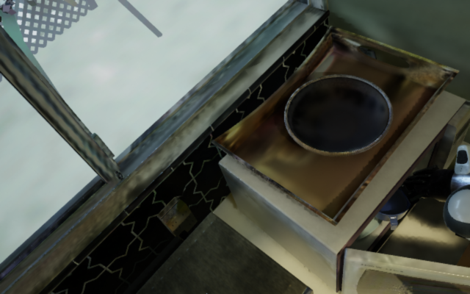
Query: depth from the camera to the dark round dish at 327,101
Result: Close to 38.5 in.
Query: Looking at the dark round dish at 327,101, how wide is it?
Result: 9.8 in
